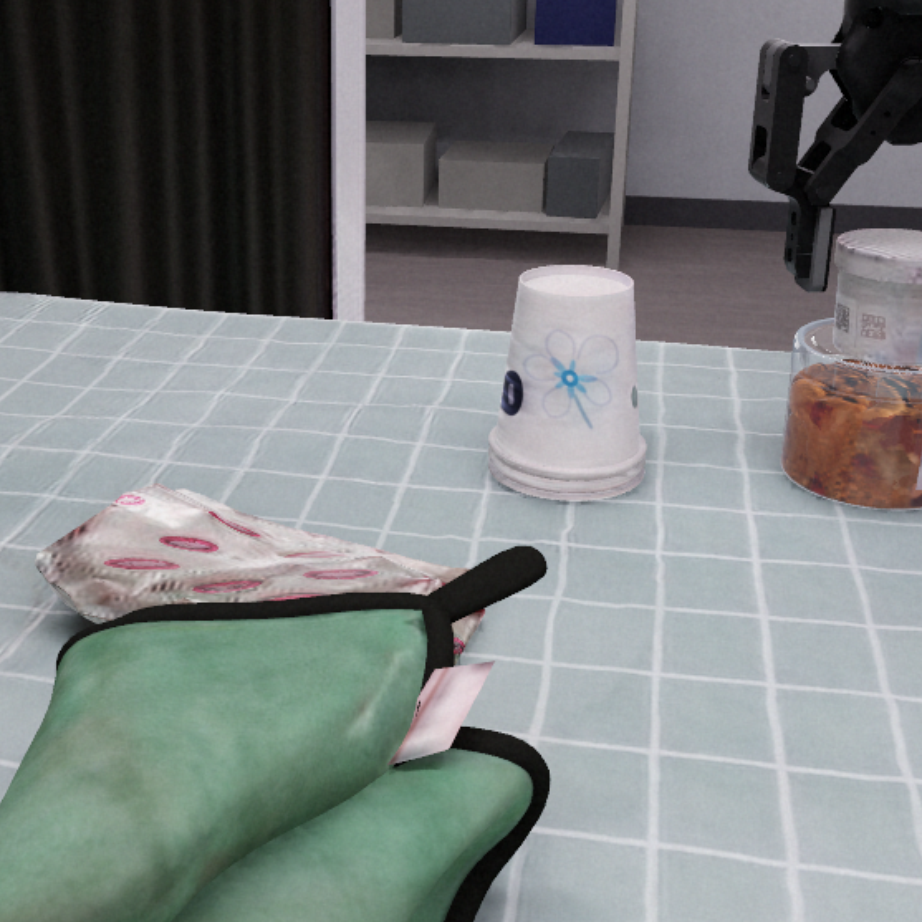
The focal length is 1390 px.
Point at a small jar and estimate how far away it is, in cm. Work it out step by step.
Location: (868, 307)
Opposite edges: (891, 364), (898, 283)
Size in pixels = sqrt((898 - 891)^2 + (364 - 283)^2) = 81 px
True size: about 3.6 cm
Depth = focal length * true size / size in pixels = 1390 * 3.6 / 81 = 61.8 cm
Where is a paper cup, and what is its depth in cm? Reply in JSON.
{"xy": [623, 477], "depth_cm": 63.4}
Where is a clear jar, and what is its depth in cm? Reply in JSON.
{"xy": [820, 452], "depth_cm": 62.6}
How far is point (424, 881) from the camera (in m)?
0.325
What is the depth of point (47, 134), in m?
1.026
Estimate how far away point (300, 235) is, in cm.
114.8
